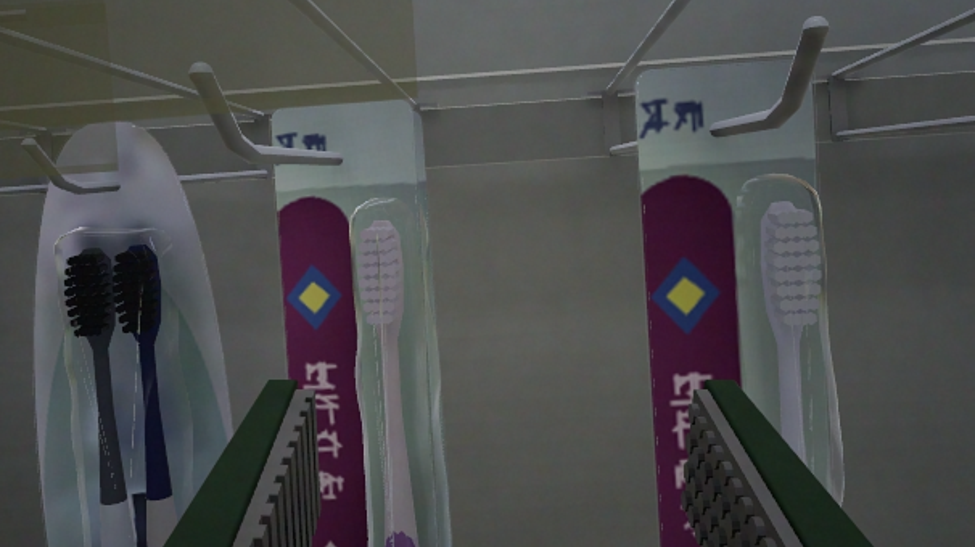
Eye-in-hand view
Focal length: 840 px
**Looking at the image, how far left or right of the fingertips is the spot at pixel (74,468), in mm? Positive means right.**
-138

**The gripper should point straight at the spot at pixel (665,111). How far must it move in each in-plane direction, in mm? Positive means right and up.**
44, 42

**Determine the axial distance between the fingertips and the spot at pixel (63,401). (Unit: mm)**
135

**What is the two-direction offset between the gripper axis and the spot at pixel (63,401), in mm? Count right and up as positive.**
-141, -65

